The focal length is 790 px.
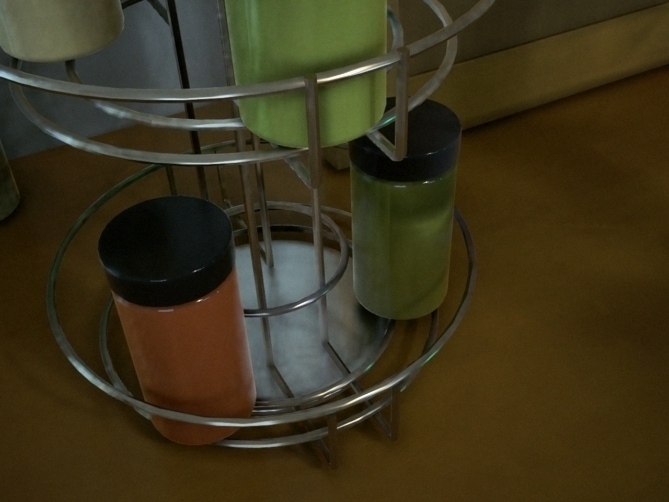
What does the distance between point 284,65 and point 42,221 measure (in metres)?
0.27

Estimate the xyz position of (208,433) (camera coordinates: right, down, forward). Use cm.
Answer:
(-4.7, 6.8, 29.5)

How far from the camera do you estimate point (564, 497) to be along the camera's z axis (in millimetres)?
291

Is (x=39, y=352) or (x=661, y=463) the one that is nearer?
(x=661, y=463)

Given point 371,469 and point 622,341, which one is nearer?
point 371,469

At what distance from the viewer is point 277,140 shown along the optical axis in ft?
0.71

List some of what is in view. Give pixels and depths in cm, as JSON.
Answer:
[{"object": "wire spice rack", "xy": [307, 288], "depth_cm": 37.2}]

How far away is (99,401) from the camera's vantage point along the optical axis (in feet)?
1.09

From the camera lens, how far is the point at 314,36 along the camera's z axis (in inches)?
7.64

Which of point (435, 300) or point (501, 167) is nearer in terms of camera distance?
point (435, 300)

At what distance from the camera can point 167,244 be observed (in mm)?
255

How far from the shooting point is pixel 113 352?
354mm

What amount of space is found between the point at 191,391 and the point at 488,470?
11.6 centimetres

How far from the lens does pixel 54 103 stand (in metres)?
0.47

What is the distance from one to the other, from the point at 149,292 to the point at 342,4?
109 mm

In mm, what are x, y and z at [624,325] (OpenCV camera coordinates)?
(130, 33, 355)

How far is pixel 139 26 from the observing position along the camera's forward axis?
0.47 meters

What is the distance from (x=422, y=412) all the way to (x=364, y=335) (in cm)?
4.4
